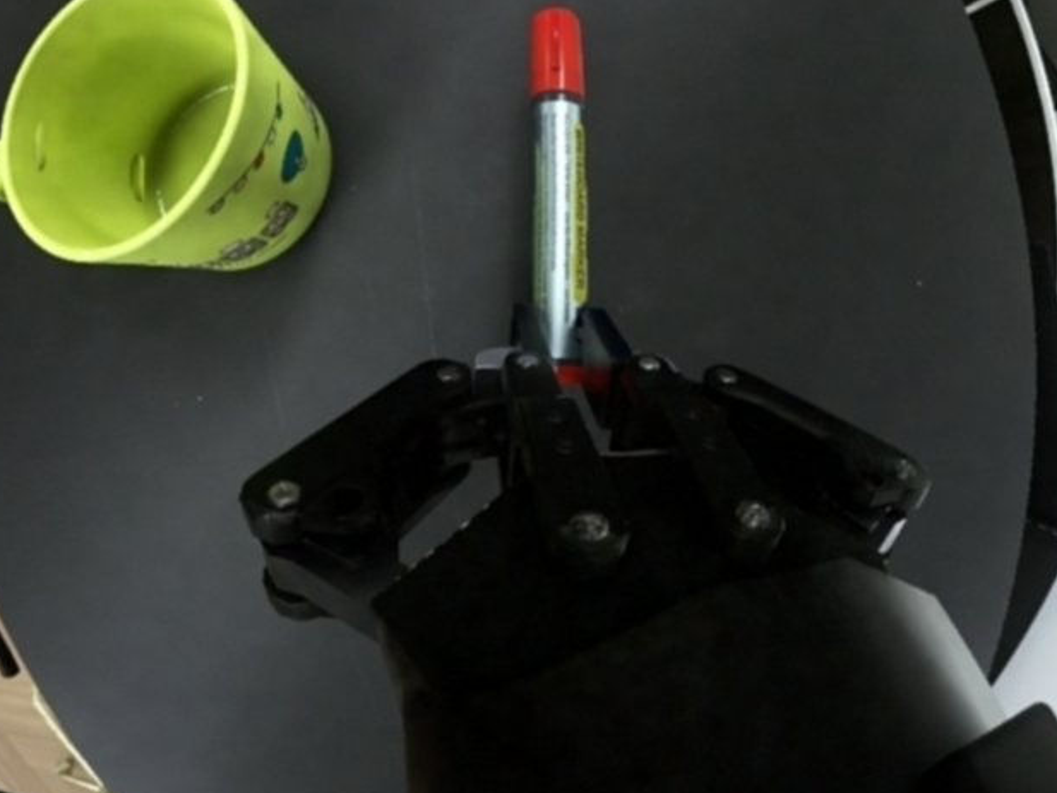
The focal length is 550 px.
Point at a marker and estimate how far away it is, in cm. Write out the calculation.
Pixel: (549, 134)
Edge pixels: (529, 237), (587, 237)
Size in the image = 587 - 529 = 58 px
Physical size: about 1.8 cm
Depth = focal length * physical size / size in the image = 550 * 1.8 / 58 = 17.1 cm
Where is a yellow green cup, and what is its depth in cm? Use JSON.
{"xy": [98, 124], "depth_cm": 15.5}
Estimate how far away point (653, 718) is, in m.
0.03
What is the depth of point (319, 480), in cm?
8.3
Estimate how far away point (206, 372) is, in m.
0.21
